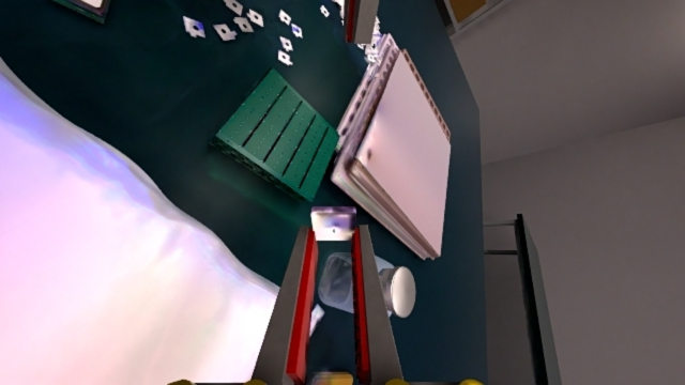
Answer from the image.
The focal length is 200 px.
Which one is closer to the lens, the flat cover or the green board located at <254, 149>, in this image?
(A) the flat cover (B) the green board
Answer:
B
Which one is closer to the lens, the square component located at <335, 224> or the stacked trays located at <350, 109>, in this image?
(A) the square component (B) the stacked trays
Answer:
A
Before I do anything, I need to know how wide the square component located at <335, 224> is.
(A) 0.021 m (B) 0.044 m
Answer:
A
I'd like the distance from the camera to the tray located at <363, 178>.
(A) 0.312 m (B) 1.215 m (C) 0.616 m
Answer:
A
